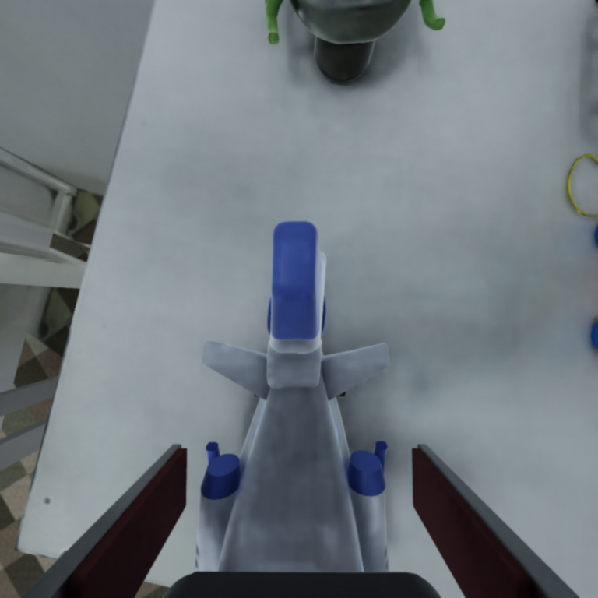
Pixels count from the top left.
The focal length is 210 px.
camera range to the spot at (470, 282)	0.14 m.
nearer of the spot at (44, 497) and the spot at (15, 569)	The spot at (44, 497).
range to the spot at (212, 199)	0.14 m.
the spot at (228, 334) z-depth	0.14 m.
